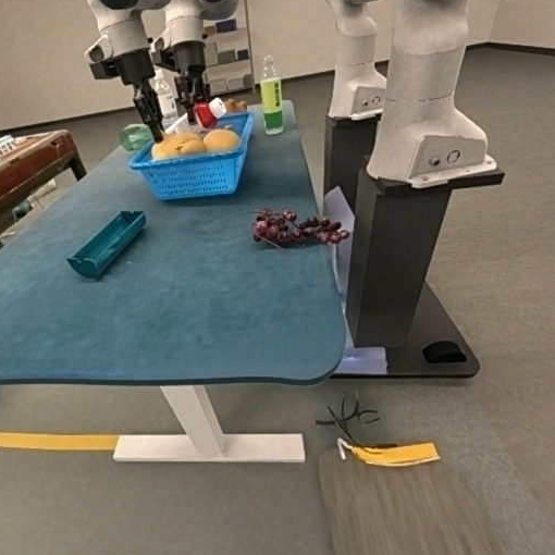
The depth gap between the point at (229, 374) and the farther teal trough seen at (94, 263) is 12.1cm.
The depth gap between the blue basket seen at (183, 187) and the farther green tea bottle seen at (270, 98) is 27.5cm.
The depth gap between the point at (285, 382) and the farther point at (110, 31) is 17.8cm.
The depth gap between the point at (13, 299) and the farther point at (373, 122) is 56.4cm.
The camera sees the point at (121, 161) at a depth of 99.6cm.
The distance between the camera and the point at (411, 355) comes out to 113.6cm.
